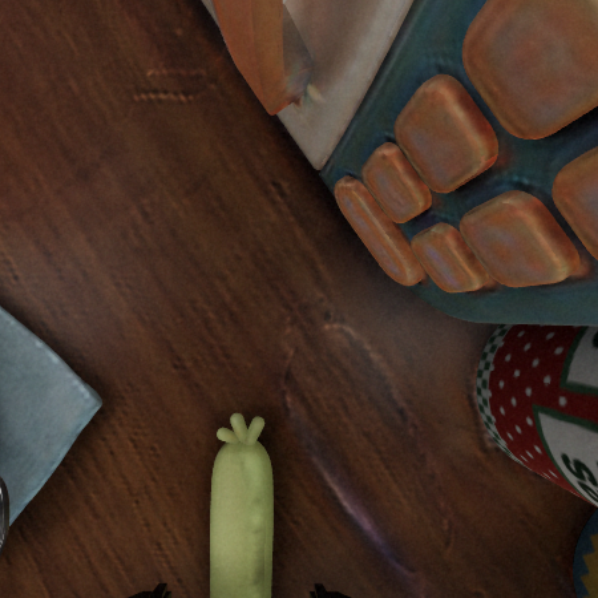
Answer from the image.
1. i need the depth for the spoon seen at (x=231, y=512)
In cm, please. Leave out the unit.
11.2
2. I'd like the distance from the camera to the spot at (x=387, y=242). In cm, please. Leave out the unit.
11.2
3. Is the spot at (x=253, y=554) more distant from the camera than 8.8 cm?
Yes.
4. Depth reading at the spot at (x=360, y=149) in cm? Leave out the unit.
9.9
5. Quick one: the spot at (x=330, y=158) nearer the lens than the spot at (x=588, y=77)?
No.
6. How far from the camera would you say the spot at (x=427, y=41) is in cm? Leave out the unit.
6.3
